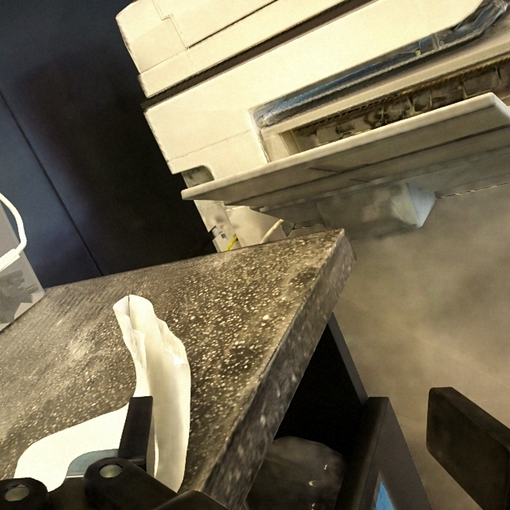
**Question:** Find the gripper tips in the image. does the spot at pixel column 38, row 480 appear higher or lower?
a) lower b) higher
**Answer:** a

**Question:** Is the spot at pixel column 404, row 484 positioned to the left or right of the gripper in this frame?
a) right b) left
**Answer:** a

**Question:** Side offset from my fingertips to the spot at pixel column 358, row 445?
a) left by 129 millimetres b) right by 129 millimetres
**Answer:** b

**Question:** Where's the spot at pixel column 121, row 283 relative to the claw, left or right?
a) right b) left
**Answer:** b

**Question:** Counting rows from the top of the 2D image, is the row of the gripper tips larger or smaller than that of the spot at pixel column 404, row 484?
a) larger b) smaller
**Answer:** b

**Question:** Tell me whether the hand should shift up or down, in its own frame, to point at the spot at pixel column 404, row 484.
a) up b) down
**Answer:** b

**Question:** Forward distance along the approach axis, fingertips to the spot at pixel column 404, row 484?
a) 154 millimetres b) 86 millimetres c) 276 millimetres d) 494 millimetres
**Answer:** c

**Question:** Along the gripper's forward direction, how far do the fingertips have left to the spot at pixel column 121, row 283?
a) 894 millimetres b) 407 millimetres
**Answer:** b

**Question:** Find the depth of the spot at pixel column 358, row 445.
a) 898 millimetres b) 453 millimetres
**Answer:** b

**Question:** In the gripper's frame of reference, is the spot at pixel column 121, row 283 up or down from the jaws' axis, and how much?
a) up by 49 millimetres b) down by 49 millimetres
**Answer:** b

